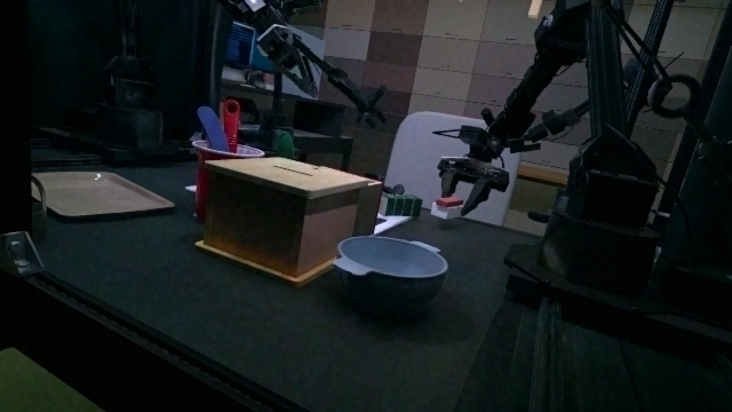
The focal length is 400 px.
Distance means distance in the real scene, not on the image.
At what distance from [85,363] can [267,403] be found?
15.7cm

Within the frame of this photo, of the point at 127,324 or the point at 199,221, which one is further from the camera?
the point at 199,221

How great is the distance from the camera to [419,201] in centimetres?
81.3

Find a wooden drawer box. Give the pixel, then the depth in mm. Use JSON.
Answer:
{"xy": [248, 198], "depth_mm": 445}

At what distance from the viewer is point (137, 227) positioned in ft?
1.723

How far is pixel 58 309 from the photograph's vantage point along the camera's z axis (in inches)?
12.43

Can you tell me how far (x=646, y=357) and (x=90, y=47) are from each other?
123.2 cm

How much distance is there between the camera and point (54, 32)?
90.4 centimetres

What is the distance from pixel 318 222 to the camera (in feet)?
1.478

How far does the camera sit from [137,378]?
0.272 metres

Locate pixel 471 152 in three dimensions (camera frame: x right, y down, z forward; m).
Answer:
(0.224, -0.113, 0.850)

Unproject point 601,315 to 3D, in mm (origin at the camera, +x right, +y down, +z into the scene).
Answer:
(267, 124, 457)

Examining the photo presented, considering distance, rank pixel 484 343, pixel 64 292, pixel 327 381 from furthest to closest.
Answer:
pixel 484 343, pixel 64 292, pixel 327 381

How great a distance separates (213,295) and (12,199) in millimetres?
178

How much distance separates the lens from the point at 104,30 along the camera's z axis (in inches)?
39.01

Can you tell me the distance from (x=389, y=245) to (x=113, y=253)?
308mm

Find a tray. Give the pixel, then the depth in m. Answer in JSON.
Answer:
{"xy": [101, 188], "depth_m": 0.651}

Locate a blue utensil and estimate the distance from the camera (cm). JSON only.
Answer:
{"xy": [215, 125], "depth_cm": 60.4}

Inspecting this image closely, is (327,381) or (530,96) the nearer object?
(327,381)

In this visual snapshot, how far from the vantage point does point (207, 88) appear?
1.213 metres

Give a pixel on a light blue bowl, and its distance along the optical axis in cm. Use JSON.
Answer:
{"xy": [413, 269], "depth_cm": 48.1}
